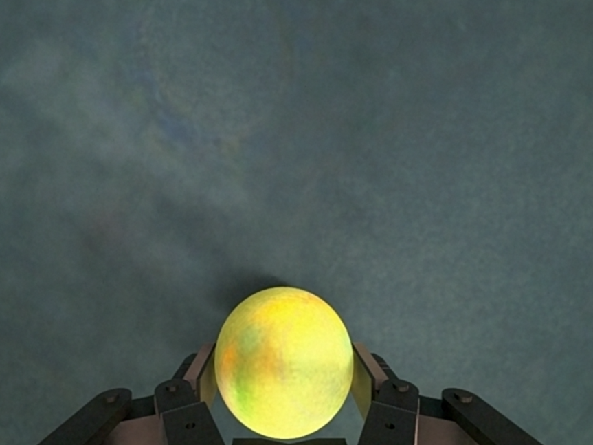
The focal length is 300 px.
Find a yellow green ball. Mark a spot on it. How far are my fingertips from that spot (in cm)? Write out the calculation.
Where the fingertips would meet: pixel (283, 362), depth ≈ 14.7 cm
Yellow green ball: pixel (288, 351), depth ≈ 11.4 cm
Ahead = object depth - fingertip depth = 11.4 - 14.7 = -3.3 cm
Right of the fingertips ≈ 0.1 cm
Down from the fingertips ≈ -1.9 cm
Total distance = √(ahead² + right² + down²) = √((-3.3)² + 0.1² + (-1.9)²) = 3.8 cm
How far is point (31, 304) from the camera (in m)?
0.176
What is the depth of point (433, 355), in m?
0.179
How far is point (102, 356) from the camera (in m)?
0.178
